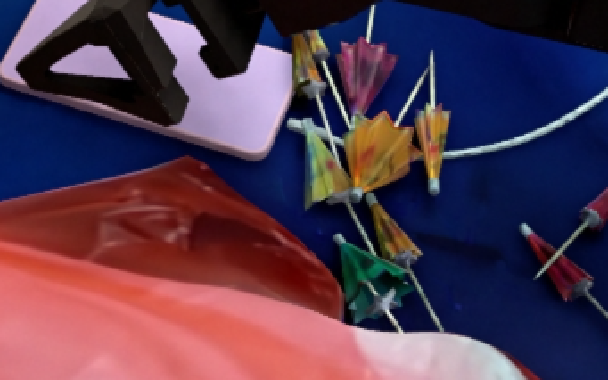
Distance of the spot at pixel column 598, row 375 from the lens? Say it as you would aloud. Seven hundred eighty-one millimetres.
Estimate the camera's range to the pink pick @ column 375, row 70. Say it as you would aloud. Eight hundred sixty-one millimetres.
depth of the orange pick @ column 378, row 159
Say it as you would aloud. Eight hundred eighteen millimetres.
